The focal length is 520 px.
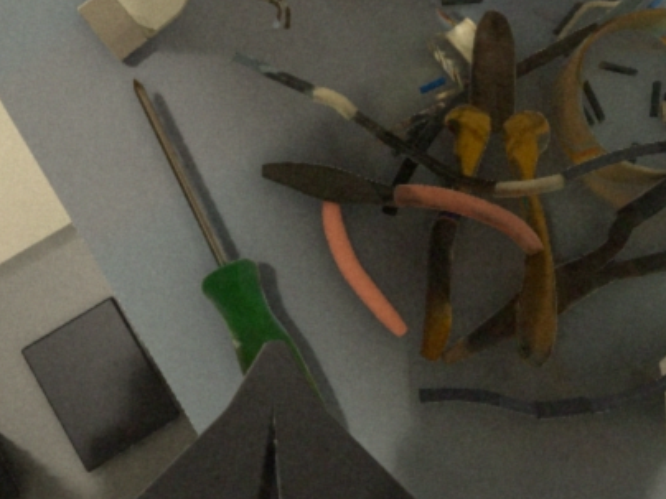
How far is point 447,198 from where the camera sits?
231 millimetres

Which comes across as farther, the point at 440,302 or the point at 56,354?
the point at 56,354

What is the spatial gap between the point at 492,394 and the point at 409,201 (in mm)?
95

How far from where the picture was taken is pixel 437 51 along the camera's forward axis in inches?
10.02

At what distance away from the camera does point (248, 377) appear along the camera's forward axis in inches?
3.53

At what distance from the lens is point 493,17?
24.8 cm

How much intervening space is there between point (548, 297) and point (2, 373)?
2.479 ft

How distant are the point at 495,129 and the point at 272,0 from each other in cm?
12.4

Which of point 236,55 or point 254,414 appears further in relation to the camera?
point 236,55

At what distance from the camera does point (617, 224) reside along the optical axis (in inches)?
9.54

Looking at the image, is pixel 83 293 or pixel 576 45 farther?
pixel 83 293

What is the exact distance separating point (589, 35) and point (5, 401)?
80.5 centimetres

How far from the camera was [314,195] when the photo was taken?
0.239 meters

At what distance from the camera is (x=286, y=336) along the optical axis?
22.2 centimetres

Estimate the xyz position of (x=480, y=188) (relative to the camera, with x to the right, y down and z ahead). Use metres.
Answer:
(0.063, -0.027, 0.230)

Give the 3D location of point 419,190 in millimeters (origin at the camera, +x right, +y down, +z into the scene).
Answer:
(38, -27, 233)

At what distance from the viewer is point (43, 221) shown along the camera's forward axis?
3.030 feet
